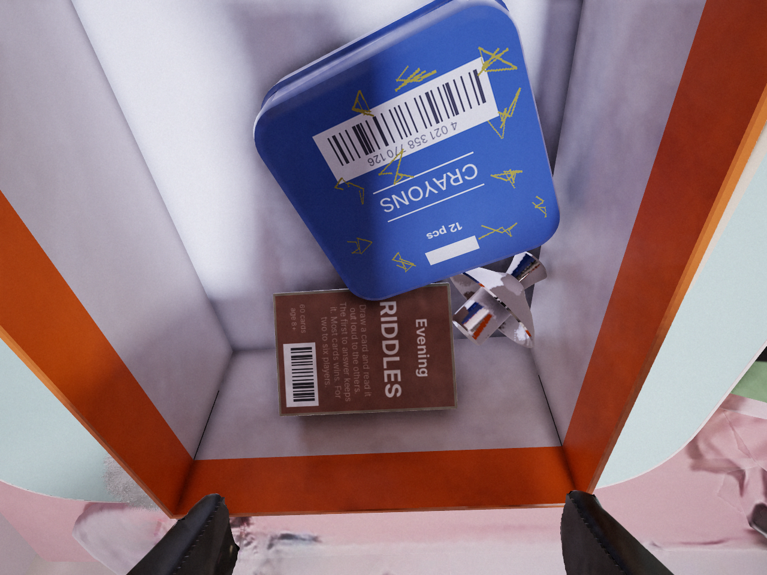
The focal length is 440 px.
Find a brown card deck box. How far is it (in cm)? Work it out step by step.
Position in the image: (320, 329)
Edges: (276, 355), (453, 345)
Apparent size = √((453 - 276)² + (355 - 345)²) = 177 px
Real size ≈ 5.6 cm
Depth = focal length × real size / apparent size = 440 × 5.6 / 177 = 13.9 cm
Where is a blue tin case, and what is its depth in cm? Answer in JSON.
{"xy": [410, 15], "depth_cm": 9.5}
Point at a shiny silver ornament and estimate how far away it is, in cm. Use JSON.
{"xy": [482, 315], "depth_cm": 13.8}
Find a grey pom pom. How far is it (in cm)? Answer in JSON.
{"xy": [124, 487], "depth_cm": 18.8}
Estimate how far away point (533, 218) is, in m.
0.111
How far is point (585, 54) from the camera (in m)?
0.104
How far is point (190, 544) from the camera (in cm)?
7.5
